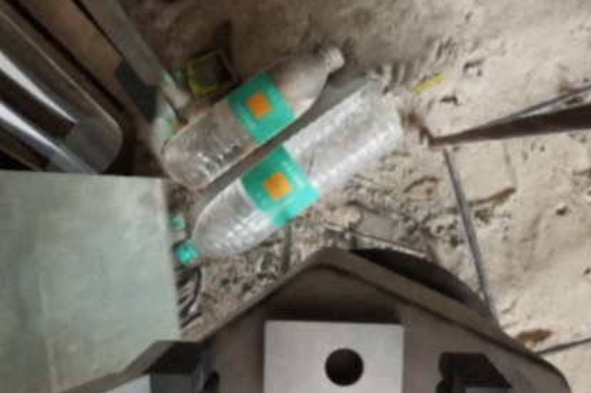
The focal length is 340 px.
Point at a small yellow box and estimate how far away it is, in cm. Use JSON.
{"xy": [205, 80], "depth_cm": 41.9}
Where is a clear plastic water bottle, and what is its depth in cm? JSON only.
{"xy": [235, 211], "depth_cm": 37.9}
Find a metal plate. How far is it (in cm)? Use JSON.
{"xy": [296, 369], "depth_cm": 9.3}
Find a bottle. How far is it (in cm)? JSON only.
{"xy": [234, 114], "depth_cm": 37.7}
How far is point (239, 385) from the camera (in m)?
0.099
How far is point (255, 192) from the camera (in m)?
0.373
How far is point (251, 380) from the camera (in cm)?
9.9
